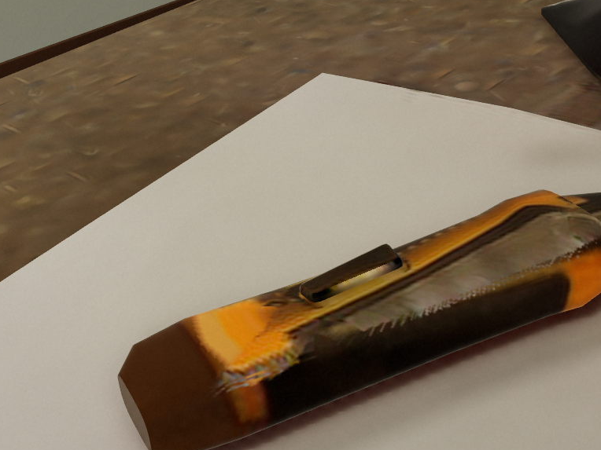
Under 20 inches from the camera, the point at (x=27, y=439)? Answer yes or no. Yes.
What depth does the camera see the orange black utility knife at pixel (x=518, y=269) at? 9.9 inches.
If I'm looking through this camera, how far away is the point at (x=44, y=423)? 9.7 inches.
